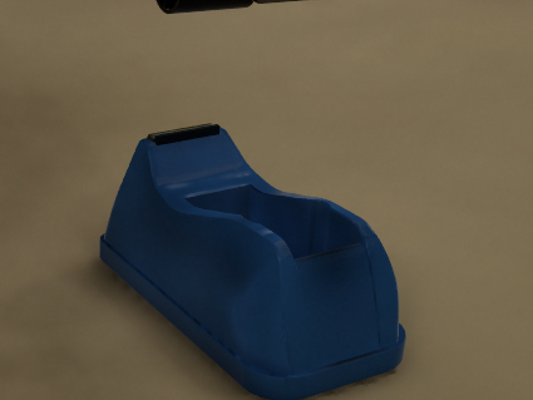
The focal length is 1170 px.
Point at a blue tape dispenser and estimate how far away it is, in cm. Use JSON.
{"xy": [284, 315], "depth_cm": 31.7}
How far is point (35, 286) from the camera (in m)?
0.383
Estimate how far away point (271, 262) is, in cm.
32.0
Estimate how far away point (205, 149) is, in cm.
38.6
